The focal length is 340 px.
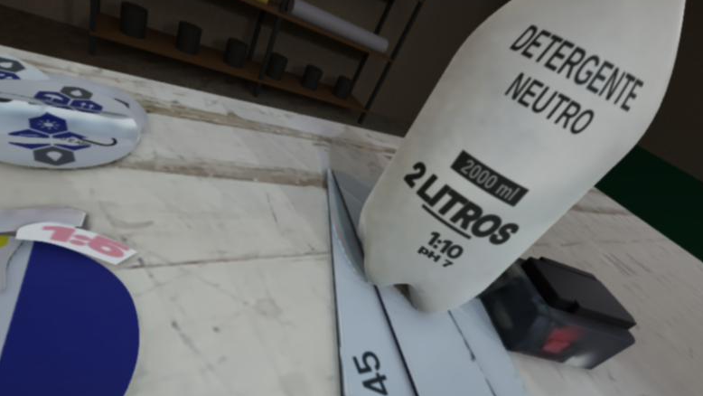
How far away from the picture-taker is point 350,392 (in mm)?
192

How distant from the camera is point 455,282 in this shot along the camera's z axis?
0.748 ft

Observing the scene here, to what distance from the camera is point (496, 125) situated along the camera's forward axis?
184mm

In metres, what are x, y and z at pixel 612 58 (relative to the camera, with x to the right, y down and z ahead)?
(0.118, -0.063, 0.164)

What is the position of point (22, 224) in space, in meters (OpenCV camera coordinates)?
(-0.185, 0.015, 0.178)

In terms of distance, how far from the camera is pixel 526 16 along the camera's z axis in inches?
7.09

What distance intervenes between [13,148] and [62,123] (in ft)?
0.157

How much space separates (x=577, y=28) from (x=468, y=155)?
7.3 cm

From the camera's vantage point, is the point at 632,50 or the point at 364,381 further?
the point at 364,381

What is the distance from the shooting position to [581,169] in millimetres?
185

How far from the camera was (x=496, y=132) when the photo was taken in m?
0.184

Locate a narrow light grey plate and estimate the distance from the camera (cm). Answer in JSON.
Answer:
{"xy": [442, 354], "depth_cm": 24.5}

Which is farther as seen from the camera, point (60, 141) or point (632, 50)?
point (60, 141)

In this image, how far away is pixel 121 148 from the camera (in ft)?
0.877

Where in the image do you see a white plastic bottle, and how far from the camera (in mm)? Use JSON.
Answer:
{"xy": [585, 46], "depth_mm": 165}

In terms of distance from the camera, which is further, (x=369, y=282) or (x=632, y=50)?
(x=369, y=282)

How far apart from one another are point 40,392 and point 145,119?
253 mm

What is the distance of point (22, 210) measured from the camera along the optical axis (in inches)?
7.28

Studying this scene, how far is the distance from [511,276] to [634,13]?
21.0 cm
